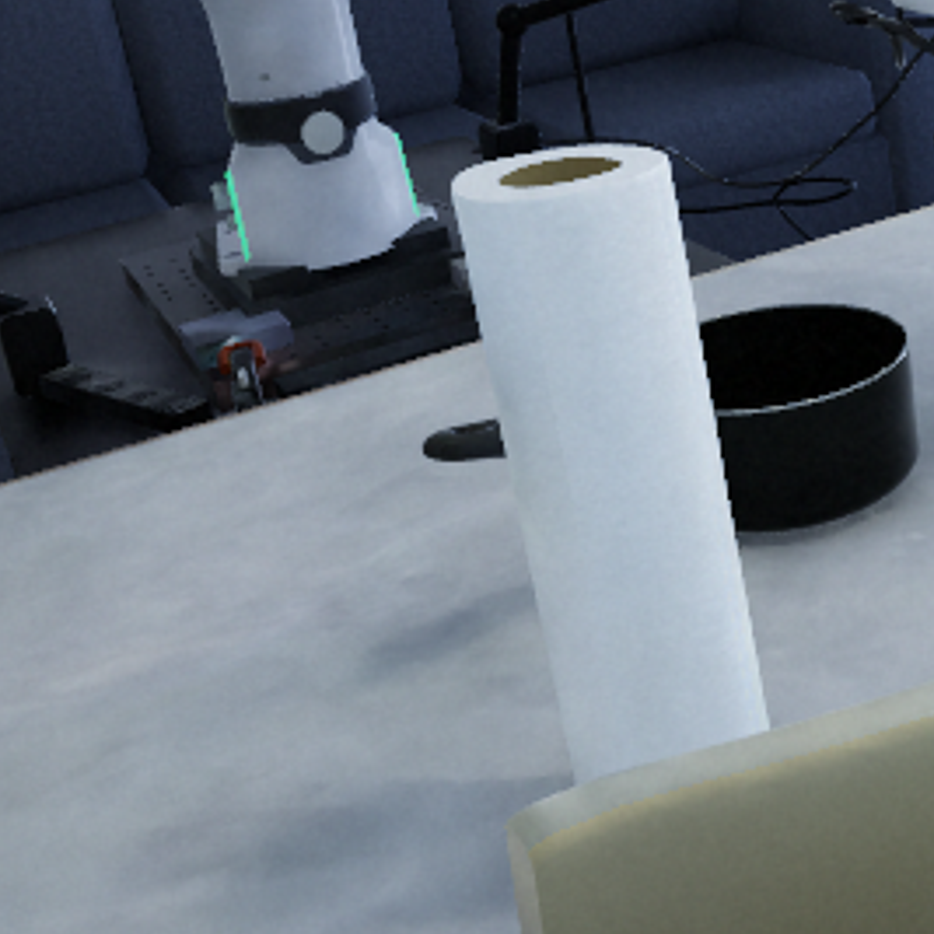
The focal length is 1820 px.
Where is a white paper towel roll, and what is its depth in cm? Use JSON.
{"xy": [606, 274], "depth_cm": 66.2}
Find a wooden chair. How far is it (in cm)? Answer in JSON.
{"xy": [900, 841], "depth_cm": 57.0}
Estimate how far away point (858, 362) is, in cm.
110.5
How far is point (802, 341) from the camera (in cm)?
112.0
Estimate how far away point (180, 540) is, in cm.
111.4
